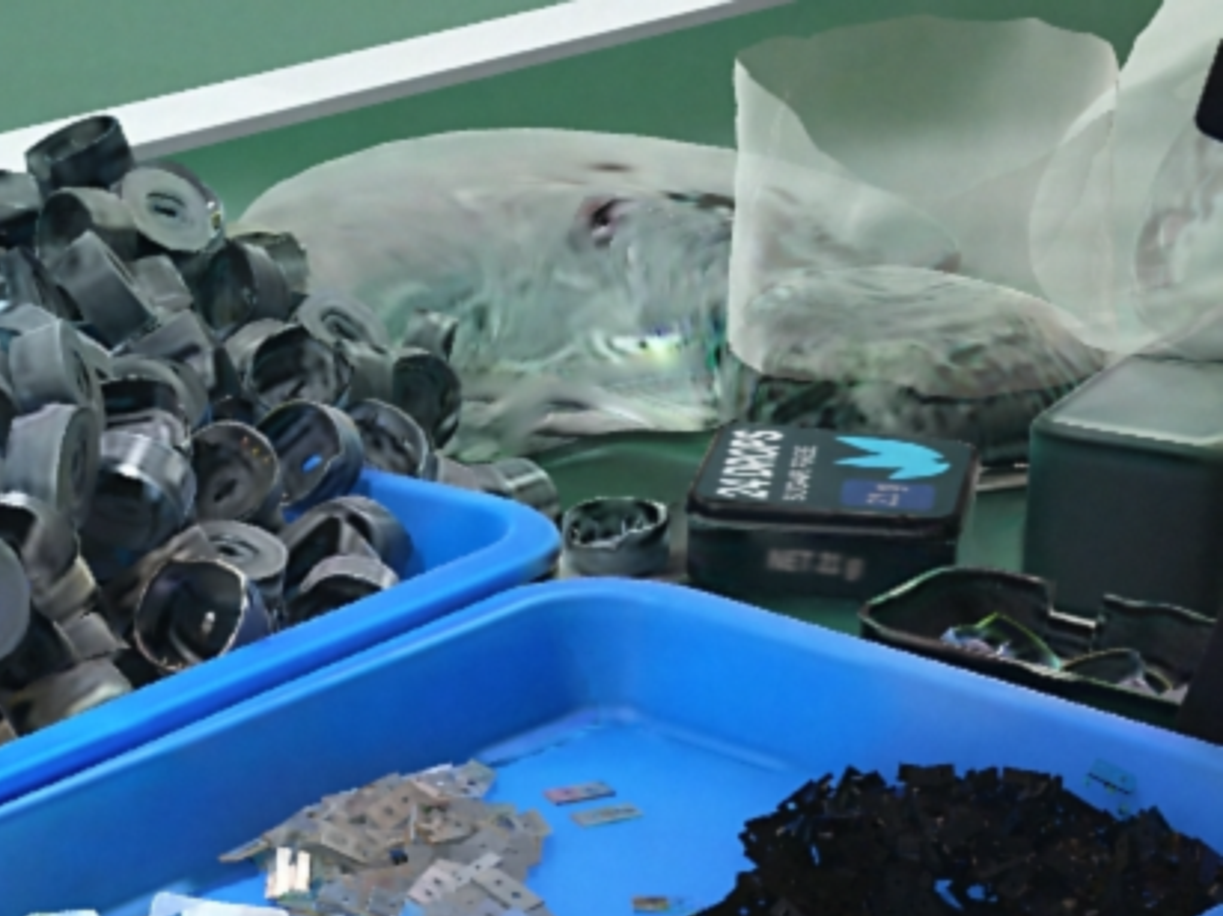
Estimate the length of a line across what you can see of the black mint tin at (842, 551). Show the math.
True span ≈ 7.0 cm
Endpoints: (684, 562), (966, 544)
Apparent span = √((966 - 684)² + (562 - 544)²) = 283 px
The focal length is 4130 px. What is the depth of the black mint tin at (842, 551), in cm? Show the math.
Depth = focal length × true span / apparent span = 4130 × 7.0 / 283 = 102.2 cm
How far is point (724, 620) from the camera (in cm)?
92.5
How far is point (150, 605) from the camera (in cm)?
90.9
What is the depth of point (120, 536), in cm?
94.3
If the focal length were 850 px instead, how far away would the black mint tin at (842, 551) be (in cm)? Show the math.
Depth = focal length × true span / apparent span = 850 × 7.0 / 283 = 21.0 cm
